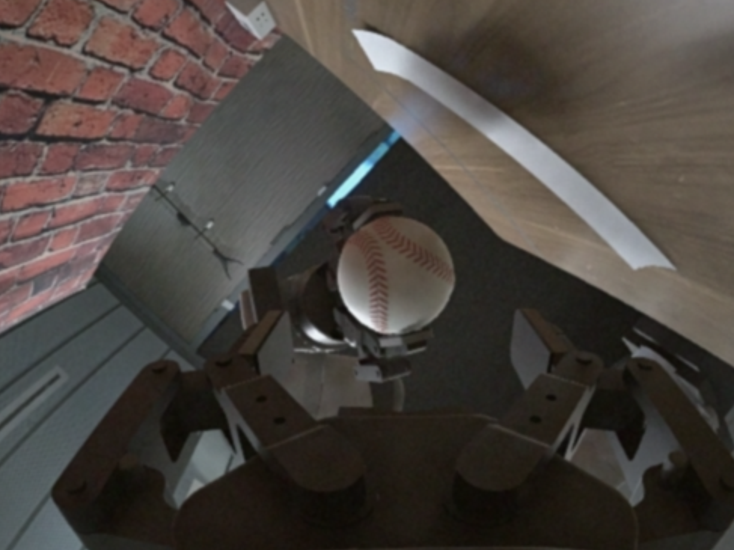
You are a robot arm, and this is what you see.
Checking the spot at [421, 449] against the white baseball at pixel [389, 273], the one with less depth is the spot at [421, 449].
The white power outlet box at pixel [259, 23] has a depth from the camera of sixty-two centimetres.
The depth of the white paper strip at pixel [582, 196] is thirty centimetres.
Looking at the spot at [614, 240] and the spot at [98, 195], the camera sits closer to the spot at [614, 240].
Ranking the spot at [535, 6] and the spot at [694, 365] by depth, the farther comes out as the spot at [694, 365].
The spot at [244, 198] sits one hundred ninety-three centimetres from the camera.
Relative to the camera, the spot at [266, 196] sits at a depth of one hundred ninety-four centimetres.
